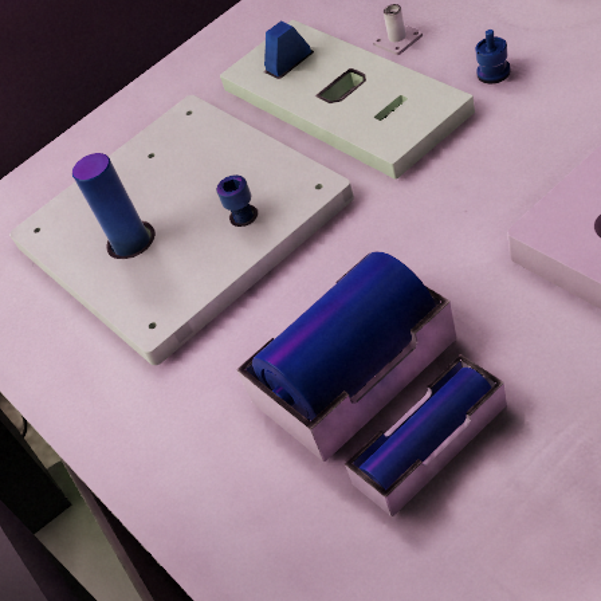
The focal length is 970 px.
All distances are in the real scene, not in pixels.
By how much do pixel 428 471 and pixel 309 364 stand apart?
0.051 metres

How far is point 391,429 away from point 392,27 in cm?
22.0

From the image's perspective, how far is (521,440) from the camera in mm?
314

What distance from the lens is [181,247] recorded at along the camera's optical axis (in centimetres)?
39.8

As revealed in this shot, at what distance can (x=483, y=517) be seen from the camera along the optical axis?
0.983 ft

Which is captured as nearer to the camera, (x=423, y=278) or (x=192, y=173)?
(x=423, y=278)

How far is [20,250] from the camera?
1.425 ft

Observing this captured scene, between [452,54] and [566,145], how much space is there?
8.3cm

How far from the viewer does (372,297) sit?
0.325m

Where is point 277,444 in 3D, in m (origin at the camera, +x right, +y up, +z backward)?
(-0.008, -0.050, -0.335)

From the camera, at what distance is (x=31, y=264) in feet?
1.402

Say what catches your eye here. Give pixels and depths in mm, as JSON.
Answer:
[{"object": "blue peg", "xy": [109, 185], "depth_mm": 378}, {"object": "thick blue cylinder", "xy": [346, 323], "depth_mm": 320}, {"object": "thin blue cylinder", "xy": [399, 447], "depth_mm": 305}]

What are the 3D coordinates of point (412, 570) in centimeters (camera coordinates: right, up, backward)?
(3.4, -8.2, -29.3)

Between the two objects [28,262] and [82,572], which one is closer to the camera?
[28,262]

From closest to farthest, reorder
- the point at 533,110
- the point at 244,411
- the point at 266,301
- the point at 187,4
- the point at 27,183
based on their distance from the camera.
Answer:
the point at 244,411, the point at 266,301, the point at 533,110, the point at 27,183, the point at 187,4

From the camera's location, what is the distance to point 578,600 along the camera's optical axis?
0.906ft

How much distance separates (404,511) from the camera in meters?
0.307

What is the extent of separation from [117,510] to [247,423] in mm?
54
